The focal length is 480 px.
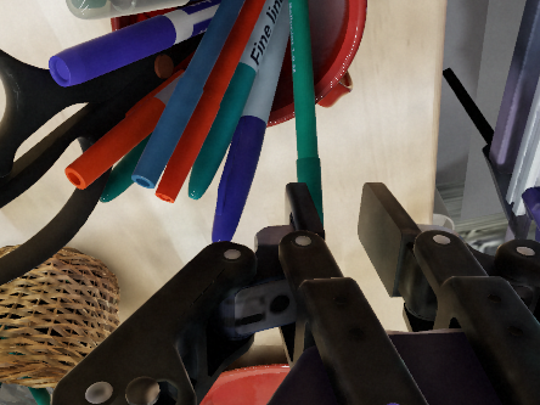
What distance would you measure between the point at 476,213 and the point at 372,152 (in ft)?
5.57

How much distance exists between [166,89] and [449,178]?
1688 mm

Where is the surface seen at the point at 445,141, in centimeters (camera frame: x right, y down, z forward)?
(56.3, -19.7, 159.5)

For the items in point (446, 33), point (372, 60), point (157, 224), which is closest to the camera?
point (372, 60)

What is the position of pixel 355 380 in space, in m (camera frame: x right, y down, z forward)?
(0.013, 0.028, 0.077)

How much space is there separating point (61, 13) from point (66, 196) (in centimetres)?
13.7

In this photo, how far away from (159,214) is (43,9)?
16.4 cm

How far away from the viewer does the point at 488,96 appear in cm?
148.0

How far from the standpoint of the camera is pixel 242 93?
0.19 metres

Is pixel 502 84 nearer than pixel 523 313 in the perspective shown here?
No

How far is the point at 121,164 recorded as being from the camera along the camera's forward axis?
0.17 meters

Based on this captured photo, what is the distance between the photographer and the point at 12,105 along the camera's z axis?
0.421 feet

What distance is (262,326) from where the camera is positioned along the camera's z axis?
12.1cm

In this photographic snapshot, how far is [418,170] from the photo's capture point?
348 mm

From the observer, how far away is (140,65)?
0.530 ft

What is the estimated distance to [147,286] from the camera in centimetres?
41.9

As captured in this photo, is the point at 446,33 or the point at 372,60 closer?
the point at 372,60
